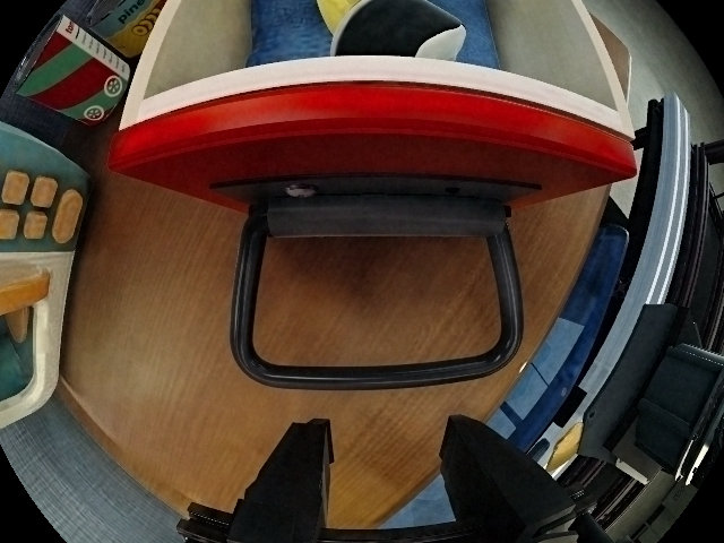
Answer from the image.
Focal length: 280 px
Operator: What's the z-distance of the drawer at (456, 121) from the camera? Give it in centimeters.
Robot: 3.5cm
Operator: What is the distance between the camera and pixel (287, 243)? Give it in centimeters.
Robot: 12.3cm
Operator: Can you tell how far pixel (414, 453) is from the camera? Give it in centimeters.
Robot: 13.0cm
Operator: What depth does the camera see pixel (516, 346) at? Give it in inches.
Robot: 3.2in
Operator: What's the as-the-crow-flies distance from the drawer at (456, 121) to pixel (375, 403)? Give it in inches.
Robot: 5.0in
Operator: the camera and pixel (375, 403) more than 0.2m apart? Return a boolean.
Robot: false
